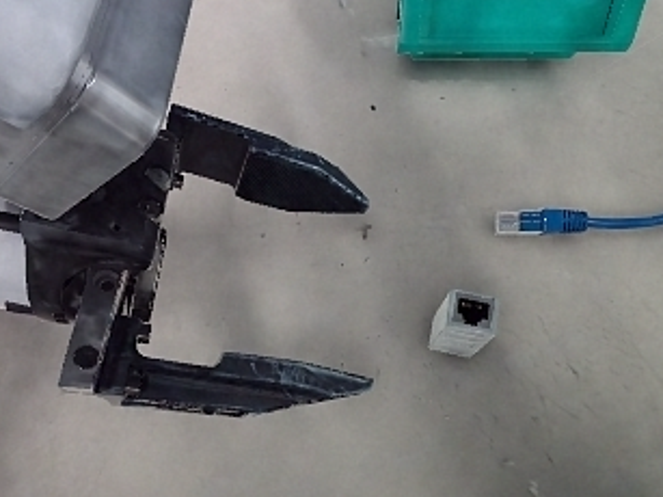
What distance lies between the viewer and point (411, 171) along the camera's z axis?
9.82 inches

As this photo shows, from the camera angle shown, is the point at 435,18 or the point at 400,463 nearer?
the point at 400,463

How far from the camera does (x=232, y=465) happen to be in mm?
173

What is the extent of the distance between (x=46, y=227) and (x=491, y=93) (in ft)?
0.837

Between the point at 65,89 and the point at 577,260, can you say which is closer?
the point at 65,89

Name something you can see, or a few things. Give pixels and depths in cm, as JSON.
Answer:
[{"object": "light grey coupler", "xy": [458, 331], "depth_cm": 17.2}, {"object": "blue cable", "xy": [564, 221], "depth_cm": 22.1}]

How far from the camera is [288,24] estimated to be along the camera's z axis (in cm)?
31.1

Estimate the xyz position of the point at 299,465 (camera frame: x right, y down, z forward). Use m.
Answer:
(-0.014, 0.096, 0.174)

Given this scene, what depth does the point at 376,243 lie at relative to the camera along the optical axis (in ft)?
0.746

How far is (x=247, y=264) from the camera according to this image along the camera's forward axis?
22.2 cm

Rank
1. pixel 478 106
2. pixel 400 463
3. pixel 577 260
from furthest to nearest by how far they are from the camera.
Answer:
1. pixel 478 106
2. pixel 577 260
3. pixel 400 463

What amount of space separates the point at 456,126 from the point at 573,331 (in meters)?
0.131

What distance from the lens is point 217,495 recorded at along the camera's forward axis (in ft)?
0.549

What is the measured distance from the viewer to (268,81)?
0.938 feet

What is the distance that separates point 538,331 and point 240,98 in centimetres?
21.7

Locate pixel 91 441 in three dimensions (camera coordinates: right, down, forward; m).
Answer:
(-0.110, 0.089, 0.178)

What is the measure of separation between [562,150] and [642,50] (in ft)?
0.311

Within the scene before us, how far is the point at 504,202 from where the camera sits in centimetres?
23.9
